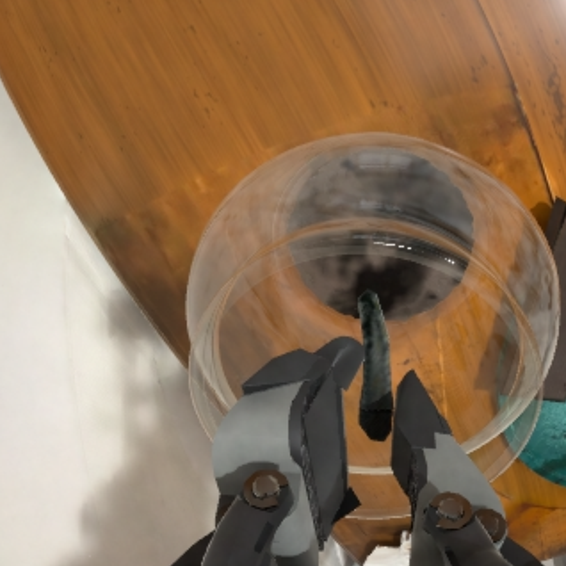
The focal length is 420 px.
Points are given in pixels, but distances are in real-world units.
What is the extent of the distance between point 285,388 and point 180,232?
227 millimetres

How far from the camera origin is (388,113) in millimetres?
231

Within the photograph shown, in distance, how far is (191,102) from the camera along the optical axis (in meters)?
0.254

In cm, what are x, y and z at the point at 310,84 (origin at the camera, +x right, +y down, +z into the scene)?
(1.1, -12.0, 23.5)

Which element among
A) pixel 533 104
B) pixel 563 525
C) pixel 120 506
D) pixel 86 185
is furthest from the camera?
pixel 563 525

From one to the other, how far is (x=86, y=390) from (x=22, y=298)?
0.275ft

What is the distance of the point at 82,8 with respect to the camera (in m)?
0.238

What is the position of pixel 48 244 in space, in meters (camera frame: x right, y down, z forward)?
(-0.191, -0.041, 0.310)

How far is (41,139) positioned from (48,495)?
25.2 centimetres

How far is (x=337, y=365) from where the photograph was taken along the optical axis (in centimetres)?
9.2

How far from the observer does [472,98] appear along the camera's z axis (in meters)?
0.215

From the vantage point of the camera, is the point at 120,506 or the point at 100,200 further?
the point at 100,200

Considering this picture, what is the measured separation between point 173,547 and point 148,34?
1.198 feet

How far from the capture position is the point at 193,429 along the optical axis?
1.208 ft

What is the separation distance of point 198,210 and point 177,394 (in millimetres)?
178

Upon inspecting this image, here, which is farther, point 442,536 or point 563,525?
point 563,525

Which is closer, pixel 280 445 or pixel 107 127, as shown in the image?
pixel 280 445

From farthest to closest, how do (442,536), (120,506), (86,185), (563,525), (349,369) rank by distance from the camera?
1. (563,525)
2. (86,185)
3. (120,506)
4. (349,369)
5. (442,536)

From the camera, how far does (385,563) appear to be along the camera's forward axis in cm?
39.4

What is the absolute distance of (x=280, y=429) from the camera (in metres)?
0.080

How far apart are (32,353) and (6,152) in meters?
0.173

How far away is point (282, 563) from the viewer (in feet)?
0.261

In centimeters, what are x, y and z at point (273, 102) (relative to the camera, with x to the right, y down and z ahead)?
(-1.0, -11.1, 24.4)
